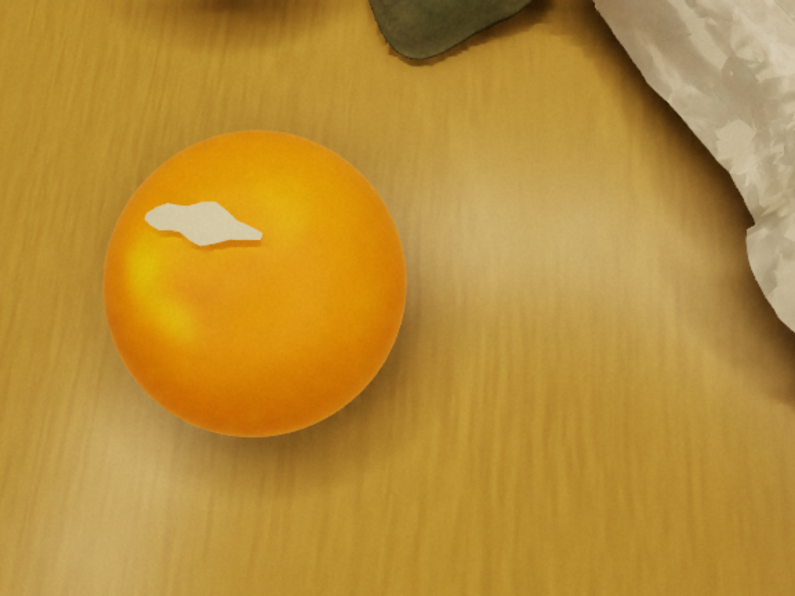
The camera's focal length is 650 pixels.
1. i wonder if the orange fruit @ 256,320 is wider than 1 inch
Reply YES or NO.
YES.
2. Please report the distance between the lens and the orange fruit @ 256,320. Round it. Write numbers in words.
Five inches.
